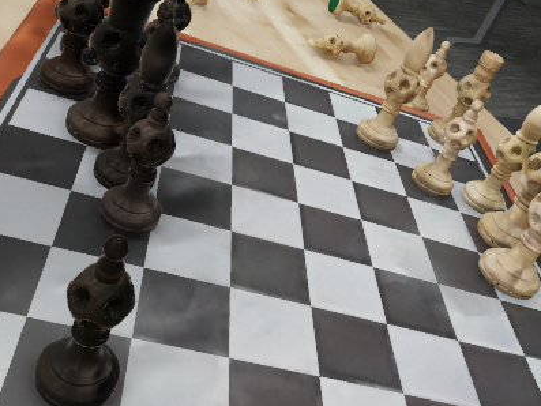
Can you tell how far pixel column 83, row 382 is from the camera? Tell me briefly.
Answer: Looks like 8.6 in.
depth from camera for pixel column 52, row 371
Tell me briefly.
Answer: Close to 8.7 in.
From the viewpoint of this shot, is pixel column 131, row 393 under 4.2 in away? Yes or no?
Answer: No
